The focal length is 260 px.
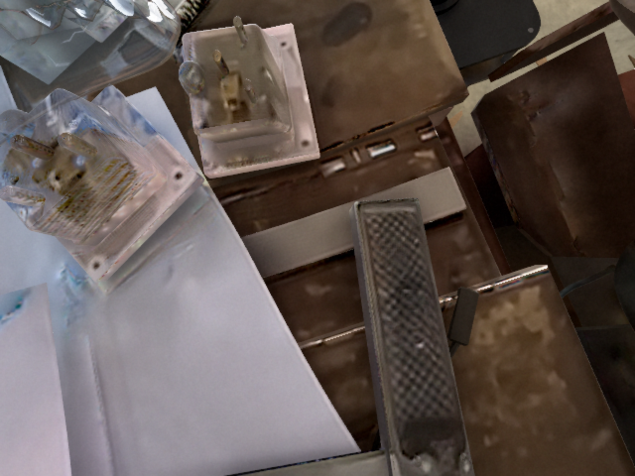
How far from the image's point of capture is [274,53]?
12.5 centimetres

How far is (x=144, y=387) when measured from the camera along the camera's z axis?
0.11m

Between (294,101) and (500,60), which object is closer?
(294,101)

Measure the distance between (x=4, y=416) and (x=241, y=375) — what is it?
0.241 ft

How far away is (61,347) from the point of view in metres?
0.12

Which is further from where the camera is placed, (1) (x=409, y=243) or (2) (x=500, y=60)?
(2) (x=500, y=60)

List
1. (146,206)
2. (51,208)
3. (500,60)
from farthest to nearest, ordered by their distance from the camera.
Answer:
(500,60)
(146,206)
(51,208)

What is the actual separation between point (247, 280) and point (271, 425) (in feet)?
0.20

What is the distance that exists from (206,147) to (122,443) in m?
0.13

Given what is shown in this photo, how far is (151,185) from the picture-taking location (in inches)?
4.44

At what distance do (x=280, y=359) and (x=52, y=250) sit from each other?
123mm

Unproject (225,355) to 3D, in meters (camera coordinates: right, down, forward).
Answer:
(-0.041, 0.052, 0.115)

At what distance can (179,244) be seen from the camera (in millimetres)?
126

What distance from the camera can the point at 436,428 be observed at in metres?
0.10

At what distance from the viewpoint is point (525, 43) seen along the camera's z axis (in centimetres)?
62.5

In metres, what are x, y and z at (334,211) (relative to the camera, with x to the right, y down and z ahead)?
(0.009, -0.014, 0.135)

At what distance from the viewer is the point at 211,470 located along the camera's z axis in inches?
4.11

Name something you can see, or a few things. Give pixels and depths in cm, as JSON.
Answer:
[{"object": "dark grey block", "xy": [464, 314], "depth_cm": 12.2}, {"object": "white electrical plate", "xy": [239, 102], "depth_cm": 11.4}, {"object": "white socket", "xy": [111, 177], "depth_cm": 10.1}]
